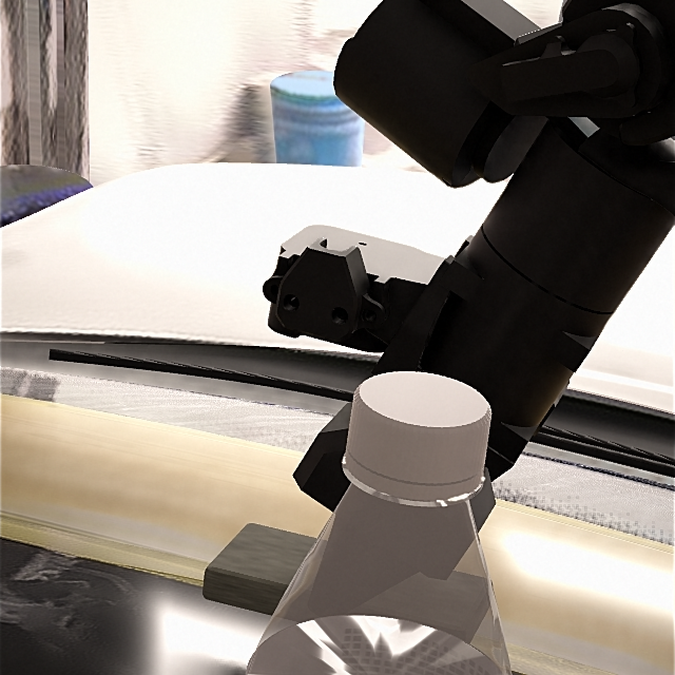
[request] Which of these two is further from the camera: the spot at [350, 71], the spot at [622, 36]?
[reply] The spot at [350, 71]
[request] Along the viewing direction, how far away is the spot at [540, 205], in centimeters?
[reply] 64.1 cm
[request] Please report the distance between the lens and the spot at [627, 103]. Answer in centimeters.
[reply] 59.2 cm
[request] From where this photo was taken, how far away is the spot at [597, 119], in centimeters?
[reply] 61.8 cm
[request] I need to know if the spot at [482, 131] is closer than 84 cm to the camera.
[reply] Yes
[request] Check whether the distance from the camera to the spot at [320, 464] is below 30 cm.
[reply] No
